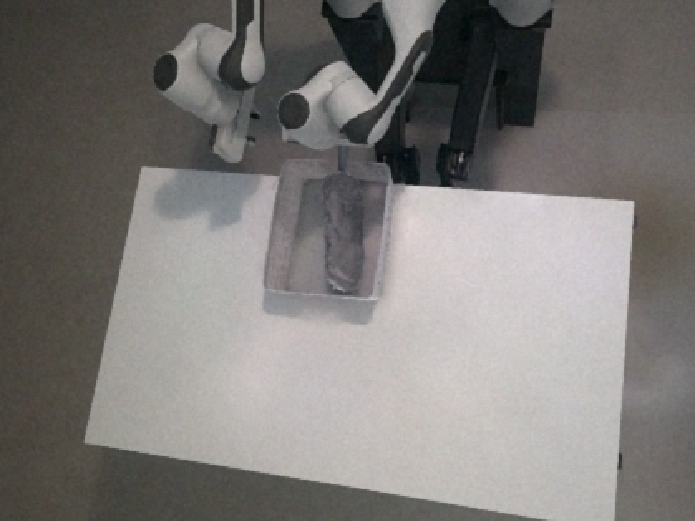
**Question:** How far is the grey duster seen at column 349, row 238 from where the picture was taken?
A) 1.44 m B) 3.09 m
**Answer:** A)

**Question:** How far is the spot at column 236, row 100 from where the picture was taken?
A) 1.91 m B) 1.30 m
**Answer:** B)

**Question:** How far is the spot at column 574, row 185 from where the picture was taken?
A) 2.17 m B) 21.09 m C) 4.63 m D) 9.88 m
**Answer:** A)

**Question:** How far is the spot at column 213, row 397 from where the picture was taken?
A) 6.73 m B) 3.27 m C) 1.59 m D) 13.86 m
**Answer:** C)

